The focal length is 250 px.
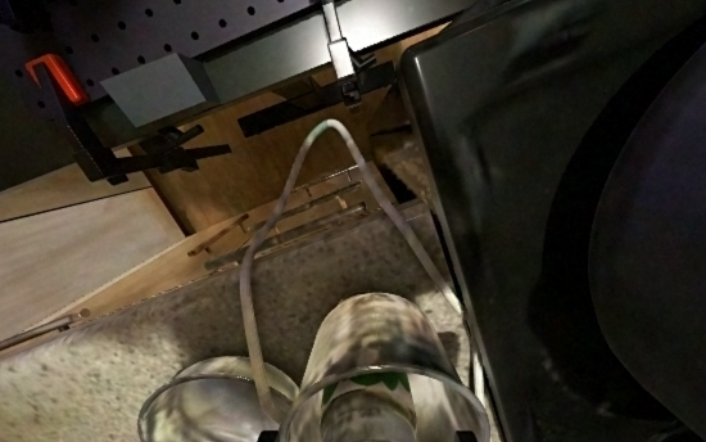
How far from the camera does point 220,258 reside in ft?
0.936

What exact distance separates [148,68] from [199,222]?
1.090 meters

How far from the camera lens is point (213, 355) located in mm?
214

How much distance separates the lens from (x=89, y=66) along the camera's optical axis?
0.732 ft

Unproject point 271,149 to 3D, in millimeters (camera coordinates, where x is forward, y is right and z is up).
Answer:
(1050, -325, 288)

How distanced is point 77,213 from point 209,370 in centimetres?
82.7

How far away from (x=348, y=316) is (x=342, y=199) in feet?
0.826

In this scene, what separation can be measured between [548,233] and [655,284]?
2.21 inches

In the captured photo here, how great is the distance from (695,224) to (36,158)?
0.457 metres

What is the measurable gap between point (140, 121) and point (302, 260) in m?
0.182

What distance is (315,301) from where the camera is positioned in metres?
0.196

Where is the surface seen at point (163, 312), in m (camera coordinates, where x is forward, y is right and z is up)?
(0.203, -0.144, -0.071)

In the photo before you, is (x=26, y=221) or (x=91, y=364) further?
(x=26, y=221)

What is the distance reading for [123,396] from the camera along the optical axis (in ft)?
0.756

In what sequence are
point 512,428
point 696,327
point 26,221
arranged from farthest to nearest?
1. point 26,221
2. point 512,428
3. point 696,327

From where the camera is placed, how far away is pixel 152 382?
0.225m

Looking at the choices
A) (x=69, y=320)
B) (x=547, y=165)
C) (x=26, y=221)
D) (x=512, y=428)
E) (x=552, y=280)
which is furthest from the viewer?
(x=26, y=221)

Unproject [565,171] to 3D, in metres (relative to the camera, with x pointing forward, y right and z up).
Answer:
(0.125, 0.110, 0.025)

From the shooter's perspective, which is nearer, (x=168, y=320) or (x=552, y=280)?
(x=552, y=280)

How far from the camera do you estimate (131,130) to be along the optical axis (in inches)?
9.89

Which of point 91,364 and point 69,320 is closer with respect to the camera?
point 91,364

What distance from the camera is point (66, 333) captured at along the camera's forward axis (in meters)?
0.229

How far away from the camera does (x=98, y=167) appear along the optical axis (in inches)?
8.74
